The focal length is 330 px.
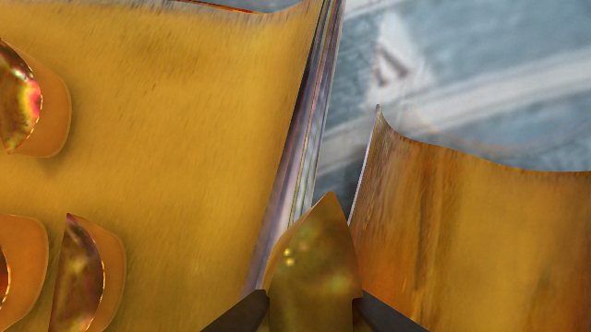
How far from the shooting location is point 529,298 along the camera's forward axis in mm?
149

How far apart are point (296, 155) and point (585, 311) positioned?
0.126m

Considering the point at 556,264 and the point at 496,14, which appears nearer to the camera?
the point at 556,264

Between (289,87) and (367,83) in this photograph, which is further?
(367,83)

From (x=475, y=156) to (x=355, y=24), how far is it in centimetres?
9.9

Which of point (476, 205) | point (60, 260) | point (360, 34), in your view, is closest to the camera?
point (60, 260)

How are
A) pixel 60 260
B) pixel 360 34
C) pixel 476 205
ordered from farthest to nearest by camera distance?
pixel 360 34
pixel 476 205
pixel 60 260

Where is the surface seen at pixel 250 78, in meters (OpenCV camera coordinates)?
(-0.023, -0.045, 0.172)

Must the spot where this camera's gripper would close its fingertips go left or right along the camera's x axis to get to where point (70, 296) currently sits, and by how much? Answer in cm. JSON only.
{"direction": "left", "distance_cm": 9.6}

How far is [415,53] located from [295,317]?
6.60 inches

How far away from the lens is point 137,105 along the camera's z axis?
0.179 meters

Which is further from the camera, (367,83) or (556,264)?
(367,83)

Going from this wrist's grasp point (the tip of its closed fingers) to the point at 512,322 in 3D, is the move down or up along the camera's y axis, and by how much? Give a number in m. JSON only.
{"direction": "down", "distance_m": 0.035}

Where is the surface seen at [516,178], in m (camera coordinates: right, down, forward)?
(0.111, 0.006, 0.167)

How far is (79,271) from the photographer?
139 millimetres

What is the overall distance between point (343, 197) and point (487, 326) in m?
0.090

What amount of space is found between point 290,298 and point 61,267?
0.119 metres

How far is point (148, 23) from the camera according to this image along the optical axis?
186mm

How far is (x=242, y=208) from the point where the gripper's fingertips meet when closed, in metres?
0.080

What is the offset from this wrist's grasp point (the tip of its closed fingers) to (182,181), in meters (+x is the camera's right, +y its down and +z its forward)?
(-0.061, -0.028, 0.088)

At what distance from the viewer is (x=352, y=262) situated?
0.074m

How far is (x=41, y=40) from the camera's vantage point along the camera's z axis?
18.3 cm

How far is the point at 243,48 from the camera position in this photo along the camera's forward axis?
0.585 feet

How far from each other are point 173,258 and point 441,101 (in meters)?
0.165

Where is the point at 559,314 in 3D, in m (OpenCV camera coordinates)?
(0.109, 0.062, 0.138)

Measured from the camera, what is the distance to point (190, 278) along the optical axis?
159mm

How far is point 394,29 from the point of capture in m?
0.192
